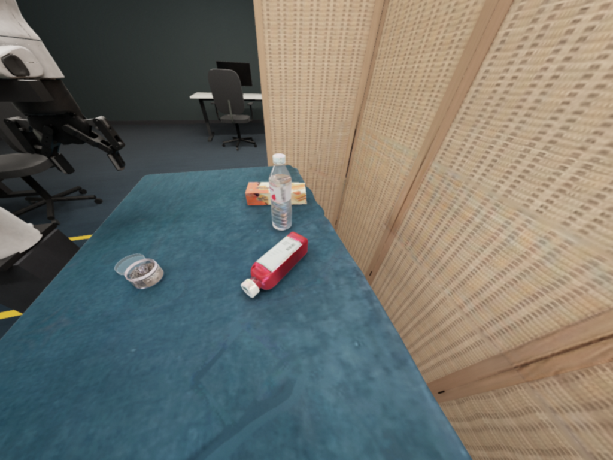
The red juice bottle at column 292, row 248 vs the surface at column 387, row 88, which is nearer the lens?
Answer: The red juice bottle at column 292, row 248.
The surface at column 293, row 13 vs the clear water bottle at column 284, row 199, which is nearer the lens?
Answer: The clear water bottle at column 284, row 199.
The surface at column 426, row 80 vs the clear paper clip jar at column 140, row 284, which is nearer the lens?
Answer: The clear paper clip jar at column 140, row 284.
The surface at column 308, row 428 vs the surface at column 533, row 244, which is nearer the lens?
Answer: The surface at column 308, row 428.
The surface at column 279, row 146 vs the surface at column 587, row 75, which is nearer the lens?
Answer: The surface at column 587, row 75.
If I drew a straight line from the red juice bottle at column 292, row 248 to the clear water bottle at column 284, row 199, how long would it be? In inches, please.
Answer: 5.8 inches.
